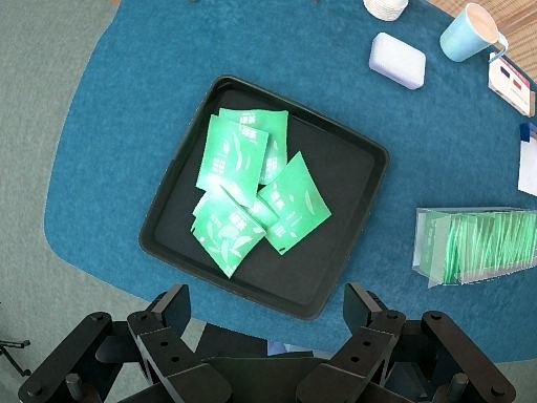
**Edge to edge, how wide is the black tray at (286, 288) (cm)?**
29

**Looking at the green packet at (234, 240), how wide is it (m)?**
0.09

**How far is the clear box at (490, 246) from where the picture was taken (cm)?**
28

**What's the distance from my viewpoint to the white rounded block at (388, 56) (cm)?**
34

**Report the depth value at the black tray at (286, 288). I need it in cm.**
39

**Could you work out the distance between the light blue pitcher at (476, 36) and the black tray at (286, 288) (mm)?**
509

